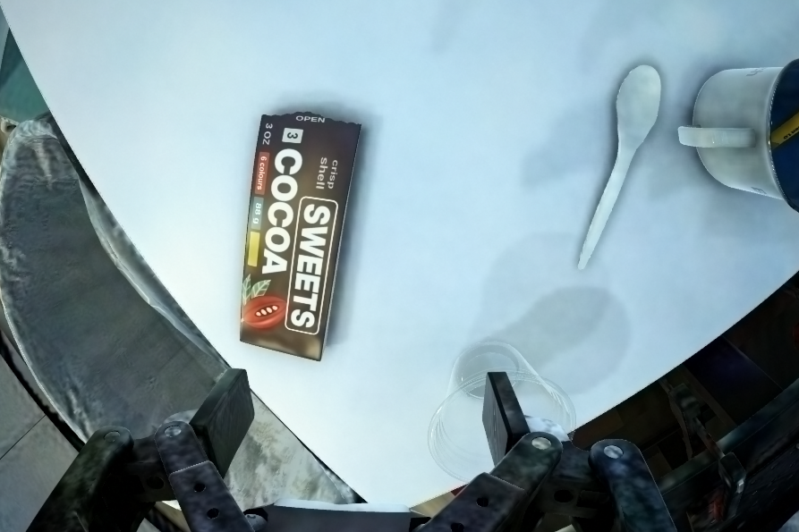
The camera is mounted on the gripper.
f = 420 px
- tell me up or down in the wrist image to point at the brown candy box at pixel column 321, row 165
(A) up
(B) down
- (A)
- If you want to line up with the white plastic spoon, is it a left or a right move?
(A) right
(B) left
- (A)
- left shift needed to align gripper with the point at column 137, row 20?
(A) Yes
(B) No
- (A)
- how far left-right is the brown candy box at pixel column 321, row 165 relative to the hand
(A) right by 4 centimeters
(B) left by 4 centimeters
- (B)
- How far in front of the end effector tip, along its axis, is the white plastic spoon?
(A) 53 centimeters
(B) 20 centimeters
(C) 12 centimeters
(D) 33 centimeters
- (C)
- What direction, left or right, puts the gripper in line with the point at column 573, row 83?
(A) right
(B) left
- (A)
